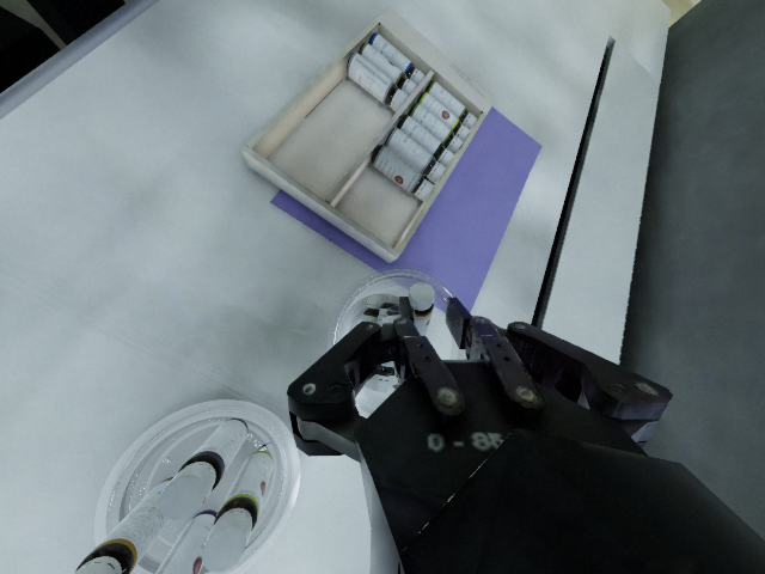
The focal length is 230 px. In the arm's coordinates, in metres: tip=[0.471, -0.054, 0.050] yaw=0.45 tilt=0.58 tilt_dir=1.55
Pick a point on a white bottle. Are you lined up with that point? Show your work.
White bottle: at (399, 81)
Where the gripper would land: (414, 310)
Gap right in the picture ~ 0.009 m (measured parallel to the ground, though from here the point appears left of the landing spot)
Gap up in the picture ~ 0.285 m
Picture right, in the arm's axes = (cos(yaw), sin(yaw)) = (cos(0.45), sin(0.45)) = (0.900, 0.435)
Picture up, in the arm's axes = (-sin(yaw), cos(yaw)) = (-0.435, 0.900)
Move = gap right * picture right + gap up * picture up = 0.009 * (0.900, 0.435) + 0.285 * (-0.435, 0.900) = (-0.116, 0.260) m
Target = tip + move = (0.471, -0.054) + (-0.116, 0.260) = (0.355, 0.206) m
Distance to move = sqrt((-0.116)**2 + 0.260**2) = 0.285 m
Lined up (within 0.02 m)? 0.285 >= 0.02, so no
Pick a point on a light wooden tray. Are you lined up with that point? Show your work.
Light wooden tray: at (331, 133)
Where the gripper would land: (414, 310)
Gap right in the picture ~ -0.071 m
Gap up in the picture ~ 0.212 m
Picture right, in the arm's axes = (cos(yaw), sin(yaw)) = (cos(0.45), sin(0.45)) = (0.900, 0.435)
Picture up, in the arm's axes = (-sin(yaw), cos(yaw)) = (-0.435, 0.900)
Move = gap right * picture right + gap up * picture up = -0.071 * (0.900, 0.435) + 0.212 * (-0.435, 0.900) = (-0.156, 0.160) m
Target = tip + move = (0.471, -0.054) + (-0.156, 0.160) = (0.315, 0.106) m
Distance to move = sqrt((-0.156)**2 + 0.160**2) = 0.223 m
Lined up (within 0.02 m)? 0.223 >= 0.02, so no
